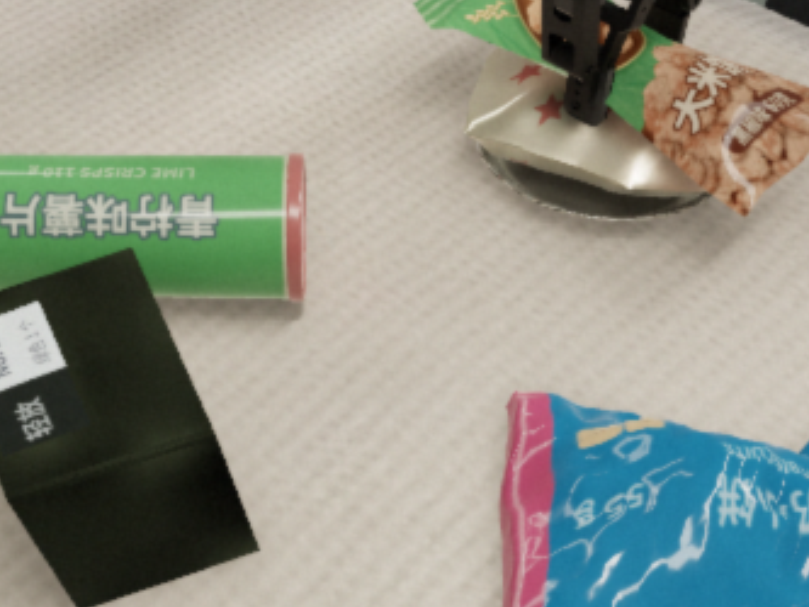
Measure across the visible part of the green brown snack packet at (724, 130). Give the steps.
Physical span ≈ 9.5 cm
Edges: (610, 92), (804, 158)
Span in the image = sqrt((804 - 610)^2 + (158 - 92)^2) = 205 px
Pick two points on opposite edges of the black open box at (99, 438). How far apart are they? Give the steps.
Physical span ≈ 13.5 cm
Edges: (35, 279), (158, 584)
Span in the image = sqrt((158 - 35)^2 + (584 - 279)^2) = 329 px
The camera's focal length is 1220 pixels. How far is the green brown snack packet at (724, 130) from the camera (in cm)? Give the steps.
Distance = focal length * physical span / span in the image = 1220 * 9.5 / 205 = 56.5 cm
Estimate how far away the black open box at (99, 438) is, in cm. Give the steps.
Distance = focal length * physical span / span in the image = 1220 * 13.5 / 329 = 50.1 cm
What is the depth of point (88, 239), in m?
0.572
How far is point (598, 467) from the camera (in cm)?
49.2
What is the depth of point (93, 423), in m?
0.456
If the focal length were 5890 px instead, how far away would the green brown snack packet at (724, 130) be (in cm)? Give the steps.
Distance = focal length * physical span / span in the image = 5890 * 9.5 / 205 = 273.0 cm
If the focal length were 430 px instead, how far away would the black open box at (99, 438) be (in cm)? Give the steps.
Distance = focal length * physical span / span in the image = 430 * 13.5 / 329 = 17.6 cm
